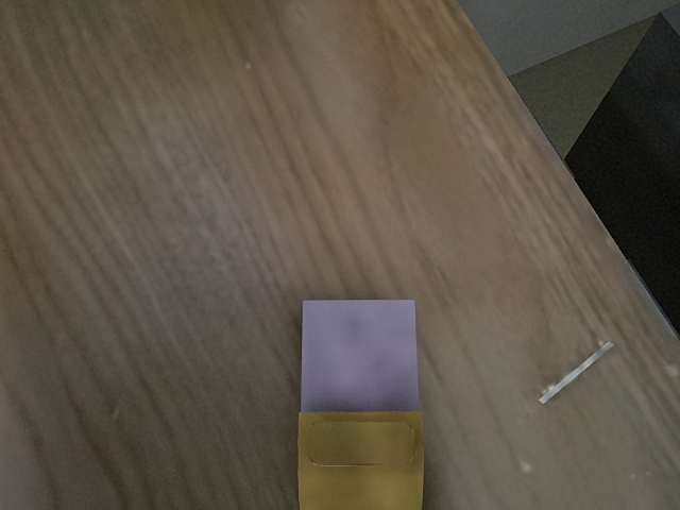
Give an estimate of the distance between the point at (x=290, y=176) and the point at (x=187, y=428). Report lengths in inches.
Around 3.6 inches
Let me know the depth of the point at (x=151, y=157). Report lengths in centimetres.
Around 24.3 centimetres
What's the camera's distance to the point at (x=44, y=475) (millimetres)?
Around 208 millimetres
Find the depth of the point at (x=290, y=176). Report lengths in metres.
Around 0.240 metres
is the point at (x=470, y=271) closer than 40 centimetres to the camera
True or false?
True
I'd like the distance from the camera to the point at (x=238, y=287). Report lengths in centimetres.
Around 22.7 centimetres
